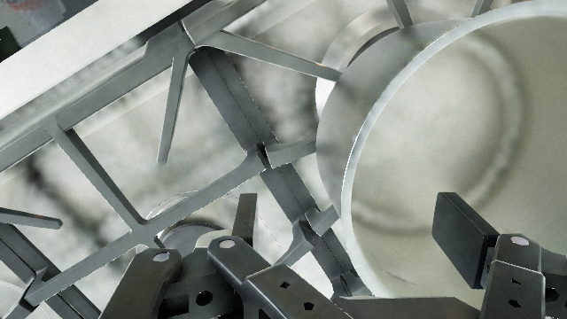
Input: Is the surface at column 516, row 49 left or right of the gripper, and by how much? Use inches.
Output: Roughly 4.9 in to the right.
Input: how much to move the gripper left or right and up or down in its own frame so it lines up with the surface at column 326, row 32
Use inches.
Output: Shift 0.6 in to the right and 2.7 in up.
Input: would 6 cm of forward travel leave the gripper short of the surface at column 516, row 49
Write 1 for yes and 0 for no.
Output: 1
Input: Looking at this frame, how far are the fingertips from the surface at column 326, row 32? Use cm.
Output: About 20.0 cm.
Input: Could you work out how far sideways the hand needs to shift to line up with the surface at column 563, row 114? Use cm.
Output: 15.3 cm to the right, roughly.
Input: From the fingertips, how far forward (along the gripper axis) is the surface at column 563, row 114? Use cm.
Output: The surface at column 563, row 114: 7.9 cm.
